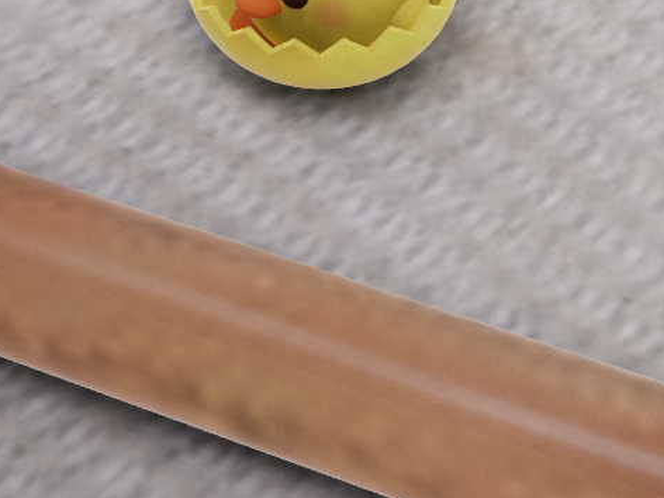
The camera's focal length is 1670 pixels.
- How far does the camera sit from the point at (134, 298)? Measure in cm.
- Somewhere near 22.2 cm.
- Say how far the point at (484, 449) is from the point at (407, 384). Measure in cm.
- It comes to 1.3 cm.
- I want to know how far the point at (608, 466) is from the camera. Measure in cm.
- Estimated at 20.4 cm.
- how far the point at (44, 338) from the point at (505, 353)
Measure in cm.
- Roughly 6.3 cm.
